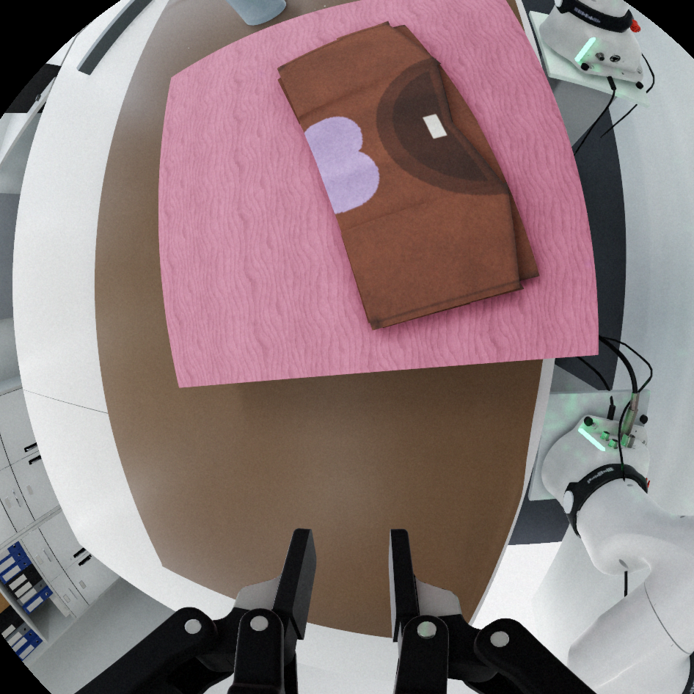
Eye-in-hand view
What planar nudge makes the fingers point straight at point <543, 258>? To point right at point <543, 258>, I need to shift 0.152 m to the right and 0.122 m up.
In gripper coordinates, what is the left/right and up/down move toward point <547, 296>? The sideways and vertical offset from the gripper's axis to point <547, 296> is 0.157 m to the right and 0.090 m up.
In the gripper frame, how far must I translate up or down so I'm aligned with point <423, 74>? In tool coordinates, the vertical delta from the gripper's pointing axis to point <423, 74> is 0.297 m up.
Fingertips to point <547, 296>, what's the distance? From the end effector fingertips to point <547, 296> it is 0.239 m.
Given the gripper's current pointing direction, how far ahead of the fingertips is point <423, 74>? To be level with point <423, 74>, the gripper must still advance 0.172 m.
